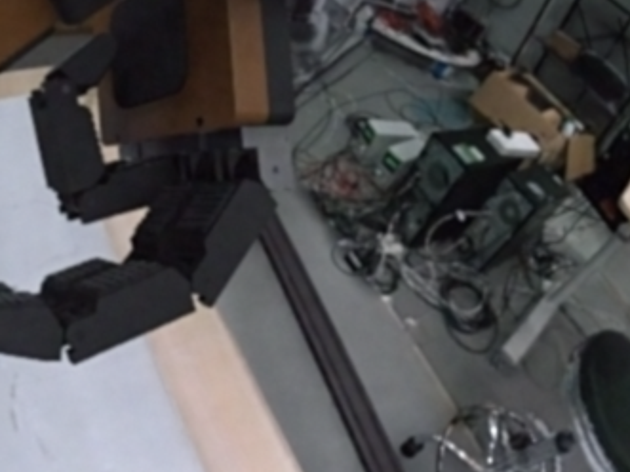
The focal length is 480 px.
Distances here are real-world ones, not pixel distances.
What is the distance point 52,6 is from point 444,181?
1.329 metres

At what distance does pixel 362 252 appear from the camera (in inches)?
55.21

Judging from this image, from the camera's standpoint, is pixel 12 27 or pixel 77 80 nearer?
pixel 12 27

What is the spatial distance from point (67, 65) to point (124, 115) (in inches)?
2.05

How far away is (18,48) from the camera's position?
0.094 meters

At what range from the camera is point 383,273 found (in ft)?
4.608

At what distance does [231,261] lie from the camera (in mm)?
182

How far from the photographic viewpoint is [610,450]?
61.8 centimetres

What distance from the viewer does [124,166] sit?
0.208 meters

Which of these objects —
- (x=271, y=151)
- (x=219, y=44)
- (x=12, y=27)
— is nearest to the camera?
(x=12, y=27)

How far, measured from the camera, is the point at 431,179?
4.535 ft

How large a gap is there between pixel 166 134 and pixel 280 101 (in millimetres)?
56

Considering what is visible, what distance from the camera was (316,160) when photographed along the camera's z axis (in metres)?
1.636

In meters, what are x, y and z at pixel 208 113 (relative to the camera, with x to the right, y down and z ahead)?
(-0.042, -0.049, 0.183)

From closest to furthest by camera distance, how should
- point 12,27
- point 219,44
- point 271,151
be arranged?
point 12,27, point 219,44, point 271,151

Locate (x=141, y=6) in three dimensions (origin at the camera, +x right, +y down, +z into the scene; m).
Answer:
(-0.078, -0.109, 0.197)

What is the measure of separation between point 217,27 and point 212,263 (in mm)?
92

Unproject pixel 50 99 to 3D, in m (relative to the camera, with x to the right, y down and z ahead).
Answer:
(-0.110, -0.058, 0.174)

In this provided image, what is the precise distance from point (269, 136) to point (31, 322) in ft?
0.389

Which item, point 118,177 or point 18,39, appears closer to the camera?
point 18,39

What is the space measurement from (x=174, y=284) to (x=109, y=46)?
0.117 m

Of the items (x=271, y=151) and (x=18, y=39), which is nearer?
(x=18, y=39)

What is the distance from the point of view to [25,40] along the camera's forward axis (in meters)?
0.094
